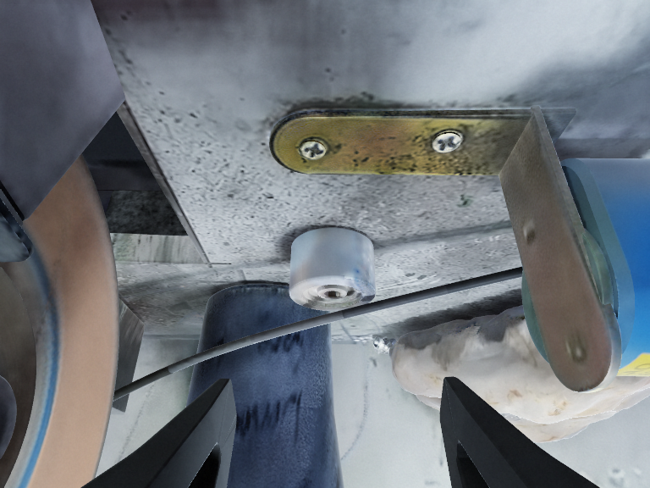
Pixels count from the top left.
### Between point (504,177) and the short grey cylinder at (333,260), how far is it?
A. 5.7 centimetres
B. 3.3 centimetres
A.

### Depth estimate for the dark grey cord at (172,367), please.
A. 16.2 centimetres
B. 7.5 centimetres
A.

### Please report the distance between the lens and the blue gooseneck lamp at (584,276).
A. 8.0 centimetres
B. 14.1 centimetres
A.

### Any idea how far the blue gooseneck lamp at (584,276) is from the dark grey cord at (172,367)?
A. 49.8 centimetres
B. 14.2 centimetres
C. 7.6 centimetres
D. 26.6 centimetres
B.

